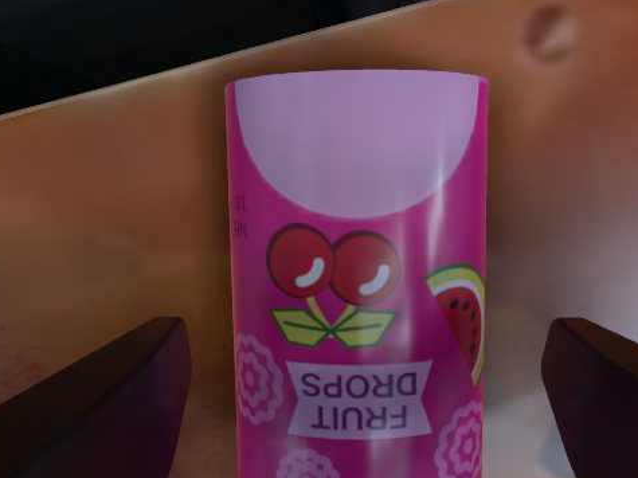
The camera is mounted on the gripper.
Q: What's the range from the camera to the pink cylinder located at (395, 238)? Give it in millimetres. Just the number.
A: 81
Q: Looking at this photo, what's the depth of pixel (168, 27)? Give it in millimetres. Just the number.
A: 323
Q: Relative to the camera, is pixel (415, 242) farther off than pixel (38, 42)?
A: Nope.
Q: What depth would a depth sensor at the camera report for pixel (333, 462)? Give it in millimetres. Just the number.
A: 85
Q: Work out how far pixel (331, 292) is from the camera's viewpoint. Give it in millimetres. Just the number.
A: 82
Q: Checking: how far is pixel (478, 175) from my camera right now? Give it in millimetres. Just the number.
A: 87
